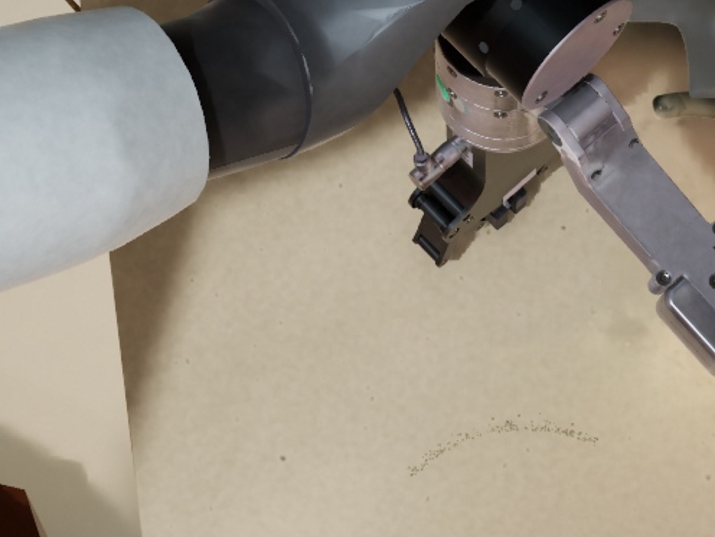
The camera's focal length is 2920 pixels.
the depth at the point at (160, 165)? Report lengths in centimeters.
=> 99.0
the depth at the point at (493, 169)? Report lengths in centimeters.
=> 127.3
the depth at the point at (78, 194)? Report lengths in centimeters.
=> 96.7
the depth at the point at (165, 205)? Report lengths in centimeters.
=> 100.6
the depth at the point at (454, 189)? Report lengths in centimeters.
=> 129.7
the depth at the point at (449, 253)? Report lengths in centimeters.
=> 133.9
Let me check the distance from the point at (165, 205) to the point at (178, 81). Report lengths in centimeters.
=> 4.3
